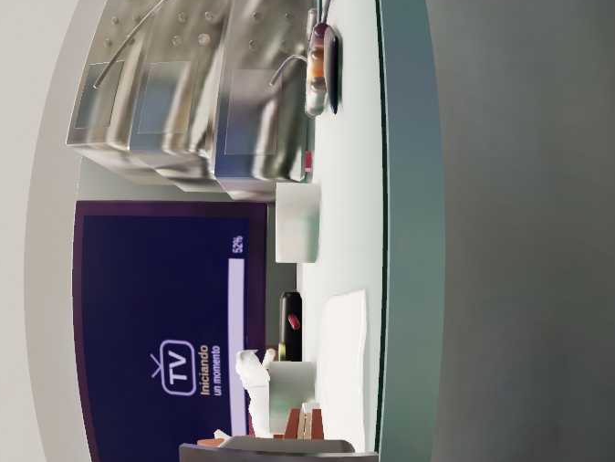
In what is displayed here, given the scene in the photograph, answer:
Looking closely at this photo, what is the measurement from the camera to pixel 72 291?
62.0cm

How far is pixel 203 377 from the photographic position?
625mm

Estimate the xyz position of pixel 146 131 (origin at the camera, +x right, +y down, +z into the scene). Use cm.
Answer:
(-24.3, -14.9, 48.9)

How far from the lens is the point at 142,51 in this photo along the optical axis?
20.31 inches

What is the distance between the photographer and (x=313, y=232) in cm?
35.7

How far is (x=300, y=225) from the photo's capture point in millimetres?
355

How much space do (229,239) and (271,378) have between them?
333 millimetres

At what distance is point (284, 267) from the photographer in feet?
2.872

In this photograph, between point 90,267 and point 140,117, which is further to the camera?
point 90,267

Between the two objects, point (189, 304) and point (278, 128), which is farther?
point (189, 304)

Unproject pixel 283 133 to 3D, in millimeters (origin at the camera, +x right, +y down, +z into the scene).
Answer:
(-33, -129, 464)

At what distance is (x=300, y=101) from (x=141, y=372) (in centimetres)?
57.1

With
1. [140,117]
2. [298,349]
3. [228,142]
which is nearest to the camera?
[228,142]

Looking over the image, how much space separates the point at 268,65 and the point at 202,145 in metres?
0.149

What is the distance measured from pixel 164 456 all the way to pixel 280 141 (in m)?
0.654

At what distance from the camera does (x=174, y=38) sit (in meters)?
0.496

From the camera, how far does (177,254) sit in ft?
2.107
